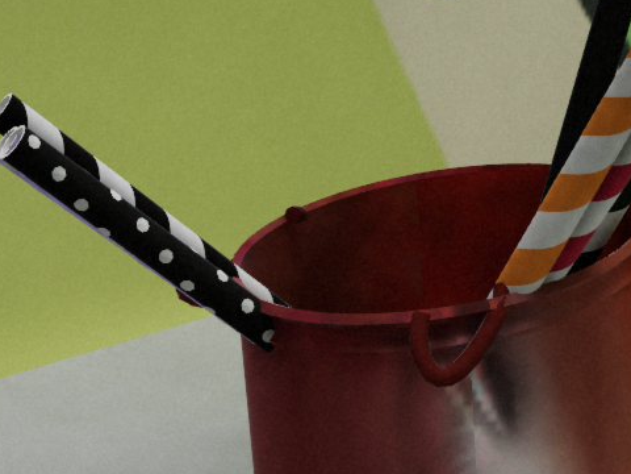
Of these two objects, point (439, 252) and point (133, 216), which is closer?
point (133, 216)

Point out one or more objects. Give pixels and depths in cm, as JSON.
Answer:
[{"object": "black dotted straw", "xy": [103, 206], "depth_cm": 72.7}]

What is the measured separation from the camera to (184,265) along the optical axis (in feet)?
2.414

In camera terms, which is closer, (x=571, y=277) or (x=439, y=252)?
(x=571, y=277)

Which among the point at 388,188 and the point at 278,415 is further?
the point at 388,188

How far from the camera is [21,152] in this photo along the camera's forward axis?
0.718m

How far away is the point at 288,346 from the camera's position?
74.1cm

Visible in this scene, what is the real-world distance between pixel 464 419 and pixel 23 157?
0.377 feet

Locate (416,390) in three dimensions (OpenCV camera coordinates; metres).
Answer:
(0.023, 0.034, 0.729)

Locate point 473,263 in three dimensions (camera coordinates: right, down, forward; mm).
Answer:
(40, 7, 819)

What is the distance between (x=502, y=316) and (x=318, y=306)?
99 millimetres

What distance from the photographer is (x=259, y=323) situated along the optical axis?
744 mm

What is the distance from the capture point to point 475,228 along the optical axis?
0.817m

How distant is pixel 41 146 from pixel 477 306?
0.103 metres

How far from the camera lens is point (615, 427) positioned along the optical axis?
0.748 m

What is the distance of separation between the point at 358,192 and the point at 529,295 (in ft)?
0.326

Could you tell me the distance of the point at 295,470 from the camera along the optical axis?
0.752 m

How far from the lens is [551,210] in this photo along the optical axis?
0.713 m
